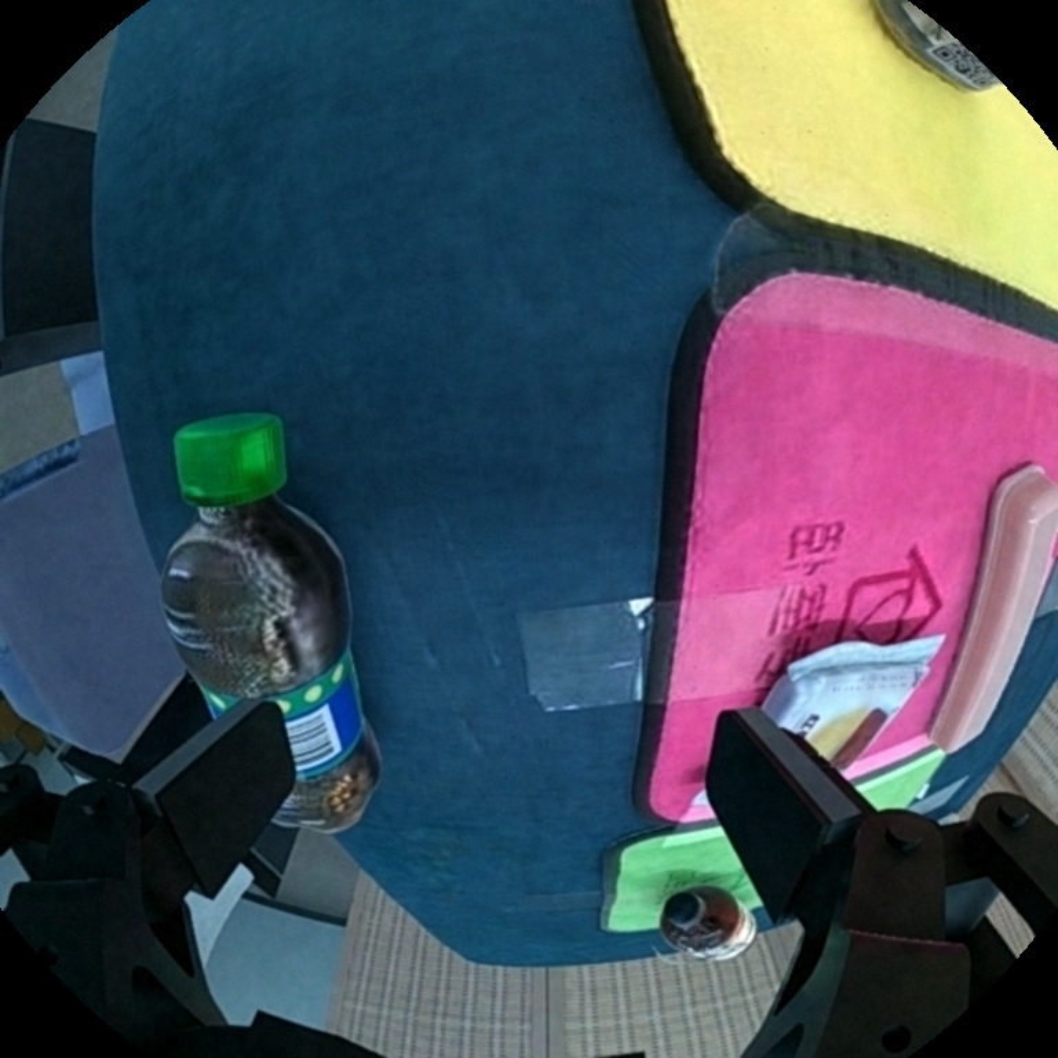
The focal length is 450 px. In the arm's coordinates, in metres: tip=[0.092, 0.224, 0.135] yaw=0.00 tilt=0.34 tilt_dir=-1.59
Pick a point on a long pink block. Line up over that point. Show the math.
Long pink block: pixel (1020, 506)
Spot straight below the gripper: (510, 567)
Error right in the image ~ 0.221 m
Error up in the image ~ 0.036 m
Image right, in the arm's axes = (cos(yaw), sin(yaw)) = (cos(0.00), sin(0.00)) = (1.000, 0.000)
Image up, in the arm's axes = (-sin(yaw), cos(yaw)) = (0.000, 1.000)
Move = error right * image right + error up * image up = 0.221 * (1.000, 0.000) + 0.036 * (0.000, 1.000) = (0.221, 0.036) m
Target = tip + move = (0.092, 0.224) + (0.221, 0.036) = (0.313, 0.260) m
Distance to move = sqrt(0.221**2 + 0.036**2) = 0.224 m
Lined up already (within 0.02 m)? 0.224 >= 0.02, so no
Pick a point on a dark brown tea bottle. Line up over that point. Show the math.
Dark brown tea bottle: pixel (711, 936)
Spot straight below the gripper: (510, 567)
Error right in the image ~ 0.144 m
Error up in the image ~ -0.293 m
Image right, in the arm's axes = (cos(yaw), sin(yaw)) = (cos(0.00), sin(0.00)) = (1.000, 0.000)
Image up, in the arm's axes = (-sin(yaw), cos(yaw)) = (0.000, 1.000)
Move = error right * image right + error up * image up = 0.144 * (1.000, 0.000) + (-0.293) * (0.000, 1.000) = (0.144, -0.293) m
Target = tip + move = (0.092, 0.224) + (0.144, -0.293) = (0.236, -0.069) m
Distance to move = sqrt(0.144**2 + (-0.293)**2) = 0.326 m
Lined up already (within 0.02 m)? 0.326 >= 0.02, so no
